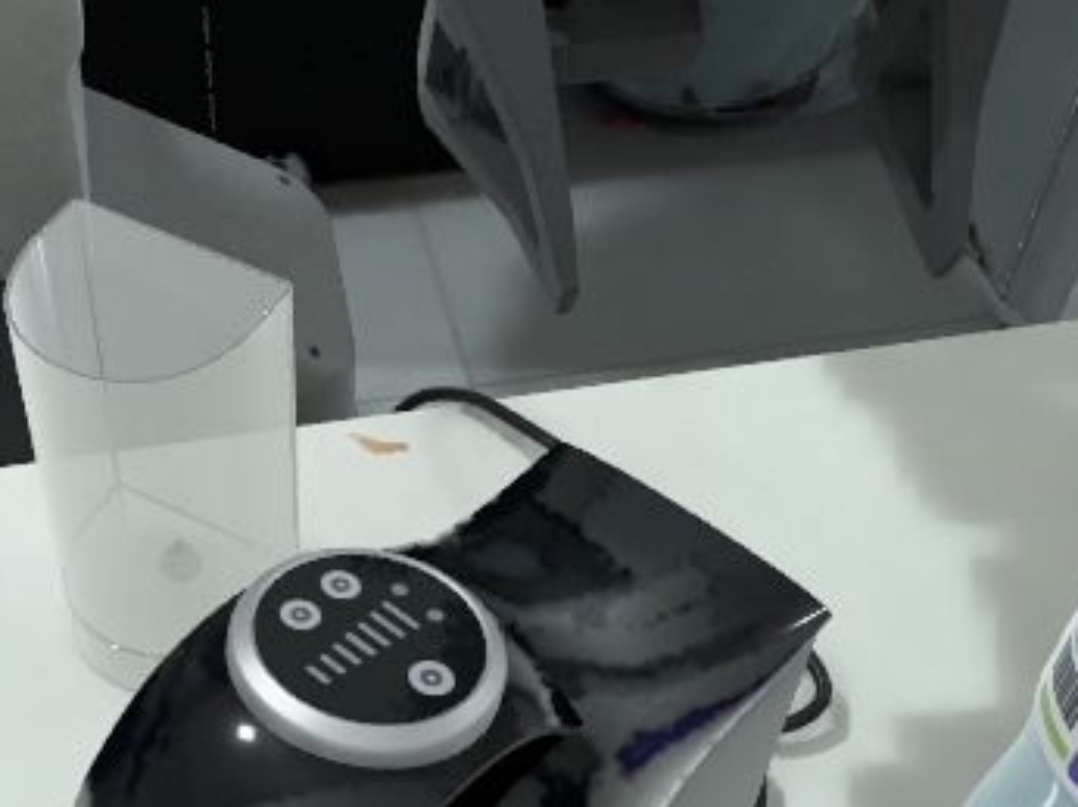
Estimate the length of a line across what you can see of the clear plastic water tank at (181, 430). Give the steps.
Physical size ≈ 9.1 cm
Edge pixels: (37, 460), (295, 407)
Apparent size = √((295 − 37)² + (460 − 407)²) = 263 px
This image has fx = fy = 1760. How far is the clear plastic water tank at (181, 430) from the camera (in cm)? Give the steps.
Distance from the camera = focal length × physical size / apparent size = 1760 × 9.1 / 263 = 60.9 cm
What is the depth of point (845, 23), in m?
1.82
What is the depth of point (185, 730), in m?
0.35
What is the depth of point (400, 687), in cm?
35.3
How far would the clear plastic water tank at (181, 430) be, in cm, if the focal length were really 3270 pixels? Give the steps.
Distance from the camera = focal length × physical size / apparent size = 3270 × 9.1 / 263 = 113.1 cm
